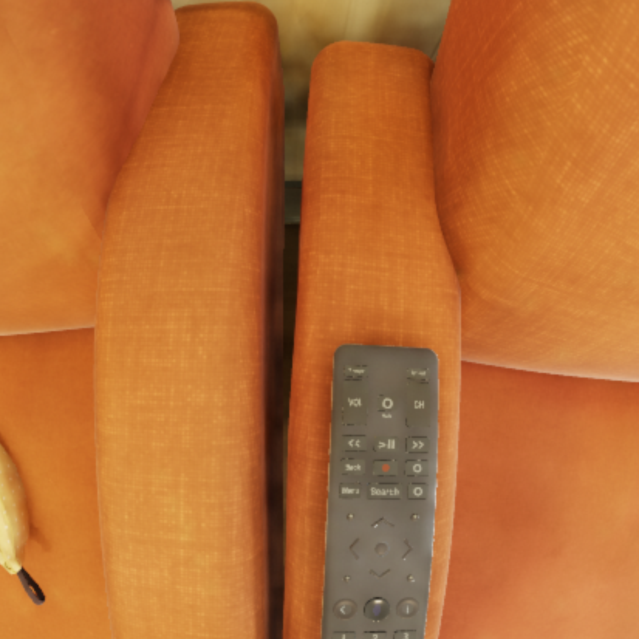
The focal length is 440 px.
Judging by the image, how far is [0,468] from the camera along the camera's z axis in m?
0.320

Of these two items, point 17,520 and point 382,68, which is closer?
point 382,68

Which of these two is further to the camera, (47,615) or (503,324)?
(47,615)

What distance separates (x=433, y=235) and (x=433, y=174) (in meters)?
0.037

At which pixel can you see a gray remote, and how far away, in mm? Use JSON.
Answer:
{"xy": [390, 415], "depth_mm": 172}

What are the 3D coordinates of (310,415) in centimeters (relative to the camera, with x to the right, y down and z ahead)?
(-0.4, 4.3, 19.5)

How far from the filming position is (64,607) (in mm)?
331

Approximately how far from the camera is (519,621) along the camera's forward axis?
1.184ft

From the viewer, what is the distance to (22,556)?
29.8 cm

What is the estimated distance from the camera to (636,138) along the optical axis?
11.6 cm

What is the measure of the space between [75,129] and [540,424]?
433 mm

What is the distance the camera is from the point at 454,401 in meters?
0.206

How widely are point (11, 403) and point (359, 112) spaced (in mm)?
393

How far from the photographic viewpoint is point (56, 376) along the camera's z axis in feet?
1.185

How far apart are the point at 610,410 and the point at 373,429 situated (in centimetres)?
36.6

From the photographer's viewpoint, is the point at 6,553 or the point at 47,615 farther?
the point at 47,615

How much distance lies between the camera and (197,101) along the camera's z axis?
217 mm

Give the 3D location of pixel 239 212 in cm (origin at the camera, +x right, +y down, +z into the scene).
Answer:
(-3.8, -5.2, 20.8)
